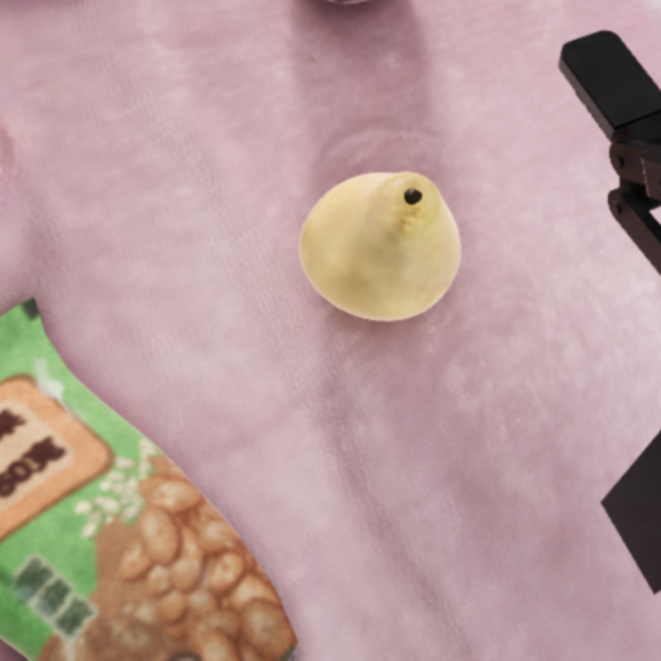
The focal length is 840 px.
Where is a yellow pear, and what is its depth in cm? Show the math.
Pixel: (409, 266)
Opposite edges: (299, 250), (460, 243)
Size in the image = √((460 − 299)² + (250 − 243)²) = 161 px
Real size ≈ 7.4 cm
Distance from the camera = focal length × real size / size in the image = 840 × 7.4 / 161 = 38.6 cm
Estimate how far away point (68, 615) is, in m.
0.328
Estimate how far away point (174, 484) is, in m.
0.359
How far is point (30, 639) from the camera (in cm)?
32.8
